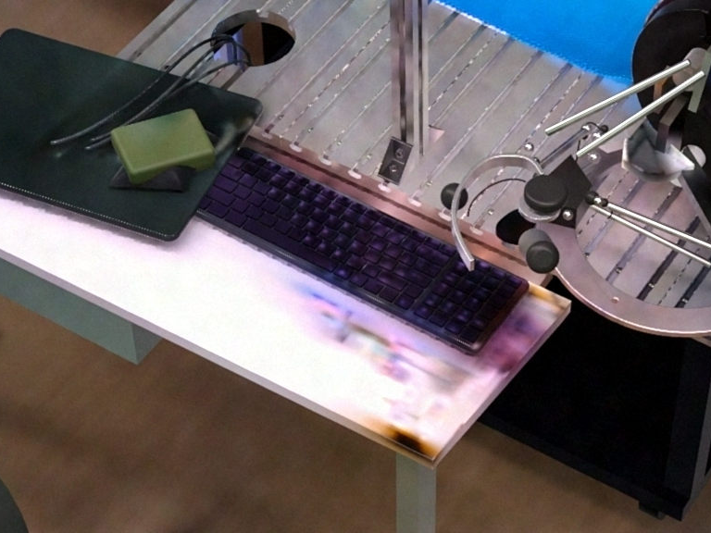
Q: Of the olive-green block seen at 163,166 and the spot at pixel 464,489, which one is farther from the camera?
A: the spot at pixel 464,489
Q: How far back from the lens is the spot at pixel 148,292? Round it. Write numbers in words.
A: eight feet
Q: In this photo, does the keyboard seen at 274,225 lie less than 5 feet from the point the shot was taken from? Reply YES or NO.
A: NO
